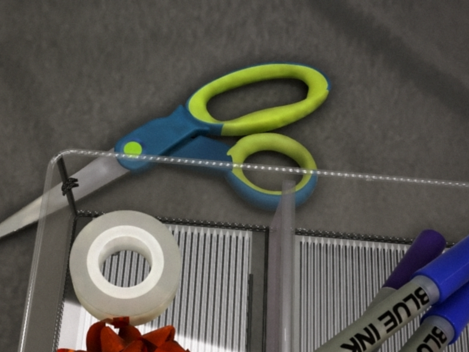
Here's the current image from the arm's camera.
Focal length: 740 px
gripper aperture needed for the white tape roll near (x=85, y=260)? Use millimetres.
The white tape roll near (x=85, y=260) is approximately 53 mm in width.

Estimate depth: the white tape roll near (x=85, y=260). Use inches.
The range from the camera to the white tape roll near (x=85, y=260) is 13.9 in.

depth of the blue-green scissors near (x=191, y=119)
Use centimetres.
From the viewpoint of this photo, the blue-green scissors near (x=191, y=119) is 39.8 cm away.

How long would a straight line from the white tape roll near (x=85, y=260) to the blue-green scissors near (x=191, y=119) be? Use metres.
The vector from the white tape roll near (x=85, y=260) to the blue-green scissors near (x=191, y=119) has a length of 0.102 m.

